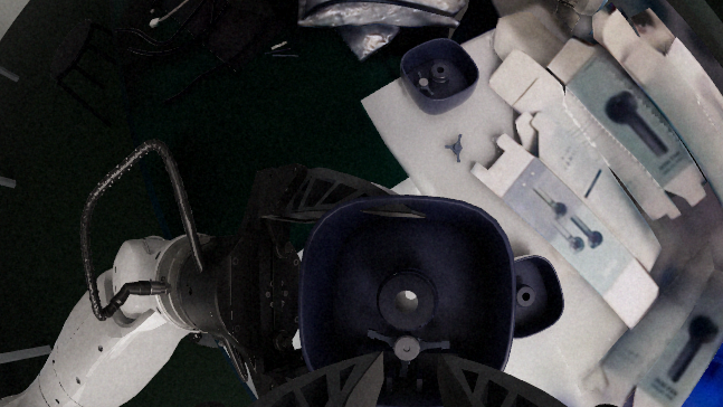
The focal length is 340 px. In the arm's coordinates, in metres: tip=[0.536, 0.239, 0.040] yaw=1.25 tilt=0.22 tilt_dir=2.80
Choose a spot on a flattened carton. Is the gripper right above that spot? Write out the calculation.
Flattened carton: at (668, 378)
Where the gripper would land: (409, 359)
Offset right in the picture ≈ 0.312 m
Offset up in the picture ≈ -0.102 m
Picture right, in the arm's axes = (cos(yaw), sin(yaw)) = (cos(1.25), sin(1.25)) = (0.315, 0.949)
Picture up, in the arm's axes = (-sin(yaw), cos(yaw)) = (-0.949, 0.315)
Move = offset right × picture right + offset up × picture up = 0.312 × (0.315, 0.949) + (-0.102) × (-0.949, 0.315) = (0.195, 0.264) m
Goal = tip + move = (0.536, 0.239) + (0.195, 0.264) = (0.731, 0.503) m
Distance to move = √(0.195² + 0.264²) = 0.328 m
Lined up (within 0.02 m)? 0.328 ≥ 0.02, so no
